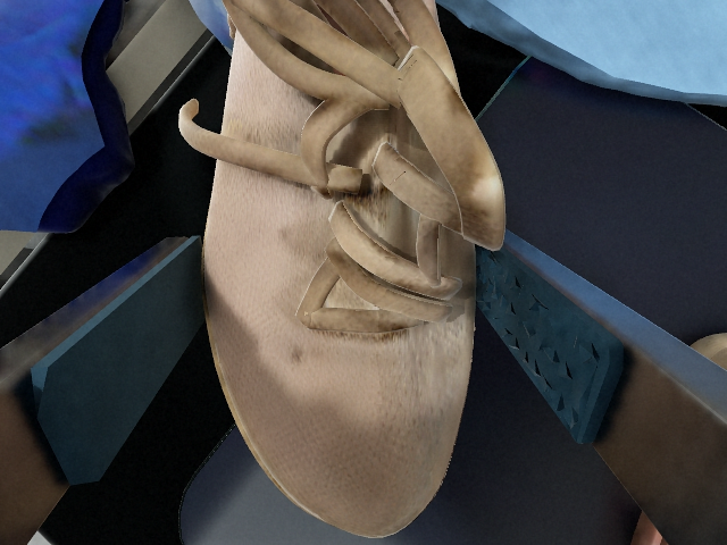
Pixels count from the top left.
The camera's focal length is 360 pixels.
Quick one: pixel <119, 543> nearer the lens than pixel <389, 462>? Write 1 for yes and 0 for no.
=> 0
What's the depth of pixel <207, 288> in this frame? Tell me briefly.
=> 8.3 centimeters from the camera.
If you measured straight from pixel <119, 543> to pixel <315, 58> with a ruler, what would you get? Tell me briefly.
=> Looks like 25.1 centimeters.
